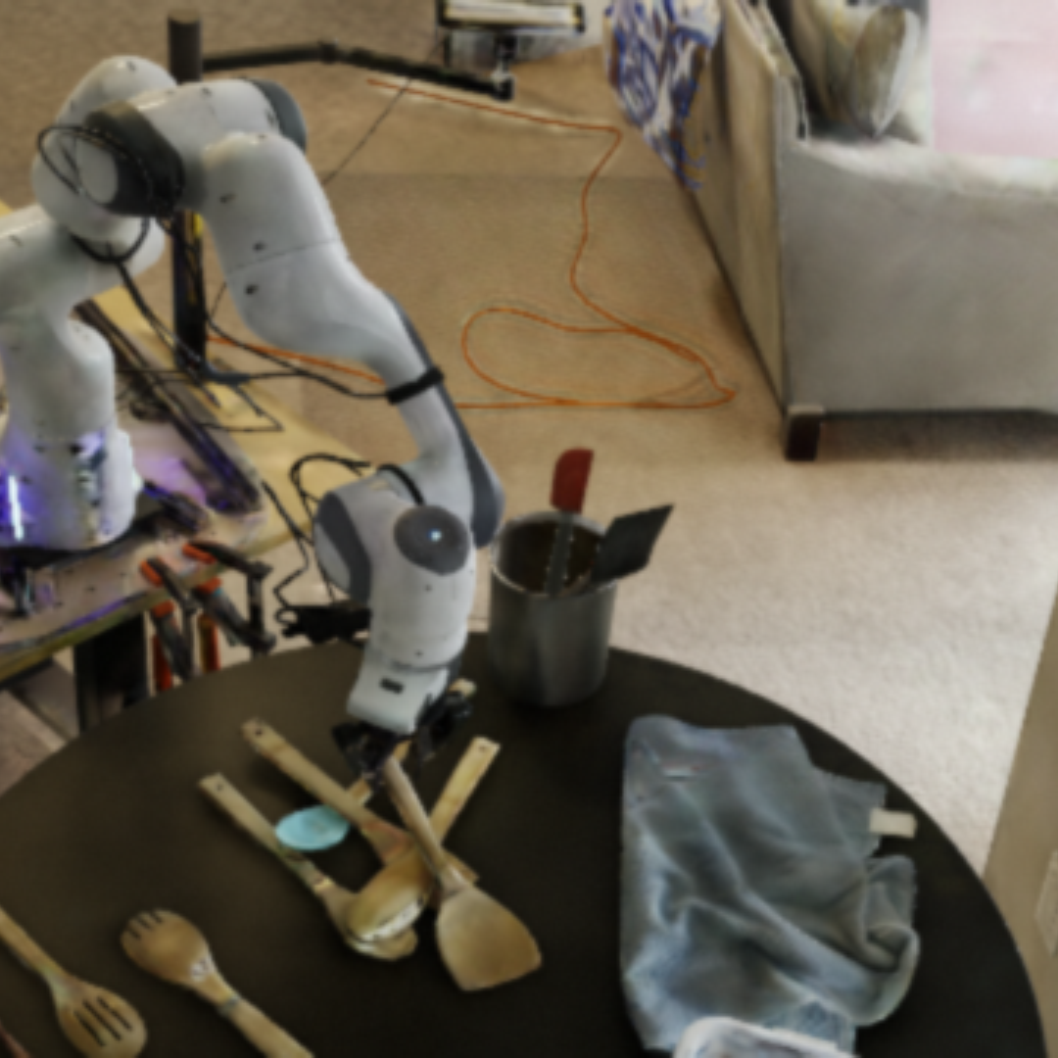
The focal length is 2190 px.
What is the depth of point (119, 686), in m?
2.57
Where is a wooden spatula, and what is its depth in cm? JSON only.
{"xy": [468, 944], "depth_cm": 204.7}
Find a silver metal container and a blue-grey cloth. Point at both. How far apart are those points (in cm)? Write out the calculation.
Silver metal container: pixel (548, 668), depth: about 230.0 cm
Blue-grey cloth: pixel (724, 912), depth: about 209.9 cm
Offset across the image: about 29.4 cm
Depth offset = 230.0 - 209.9 = 20.1 cm
Distance = sqrt(offset across the image^2 + depth offset^2) = sqrt(29.4^2 + 20.1^2) = 35.6 cm
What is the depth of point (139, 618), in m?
2.54
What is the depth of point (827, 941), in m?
2.11
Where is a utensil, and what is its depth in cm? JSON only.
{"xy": [574, 471], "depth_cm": 232.2}
